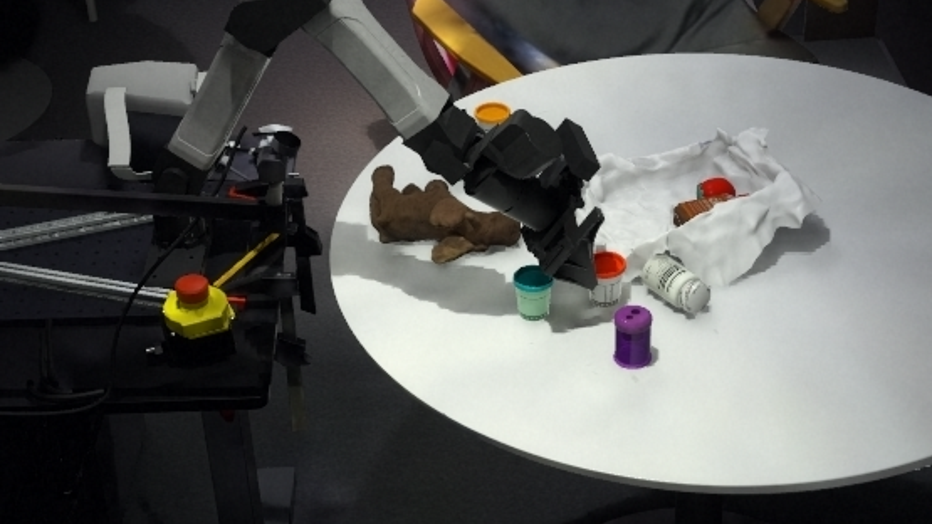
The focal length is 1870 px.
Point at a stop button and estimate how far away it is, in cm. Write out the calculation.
Pixel: (192, 311)
Edges: (186, 275), (207, 360)
Size in pixels = sqrt((207 - 186)^2 + (360 - 275)^2) = 88 px
Actual size: about 10.9 cm
Distance from the camera = focal length * actual size / size in pixels = 1870 * 10.9 / 88 = 231.6 cm
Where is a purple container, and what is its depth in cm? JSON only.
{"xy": [627, 351], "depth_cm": 220.8}
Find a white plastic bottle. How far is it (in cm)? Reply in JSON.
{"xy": [654, 272], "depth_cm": 231.7}
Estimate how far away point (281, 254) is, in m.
2.402
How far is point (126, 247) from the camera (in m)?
2.390
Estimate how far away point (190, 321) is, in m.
2.165
